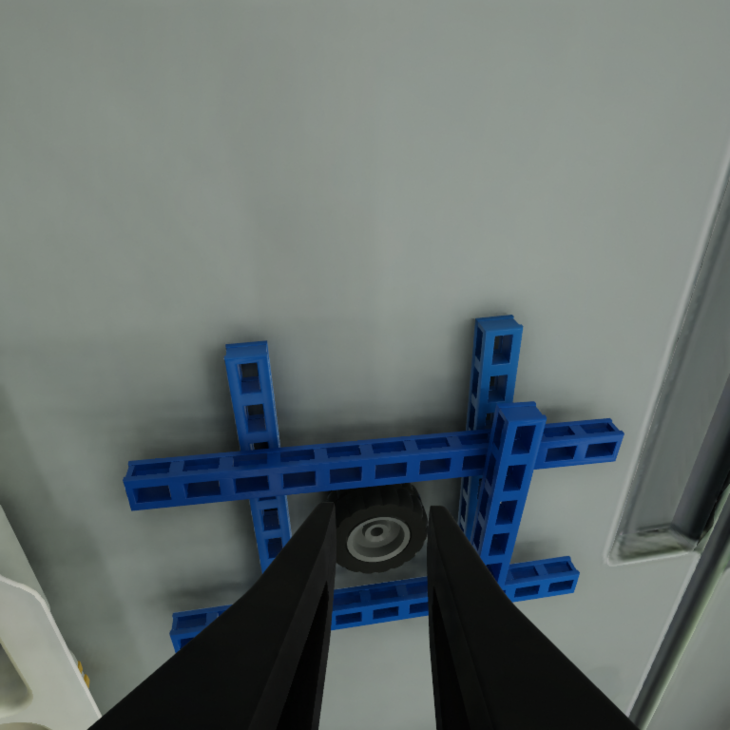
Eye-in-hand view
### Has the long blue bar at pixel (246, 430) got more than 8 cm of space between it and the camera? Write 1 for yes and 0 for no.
1

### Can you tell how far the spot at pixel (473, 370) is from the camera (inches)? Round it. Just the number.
6

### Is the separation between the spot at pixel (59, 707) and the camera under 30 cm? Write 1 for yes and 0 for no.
1

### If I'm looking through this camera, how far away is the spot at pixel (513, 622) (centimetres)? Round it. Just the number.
7

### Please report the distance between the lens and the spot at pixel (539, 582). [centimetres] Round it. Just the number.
17

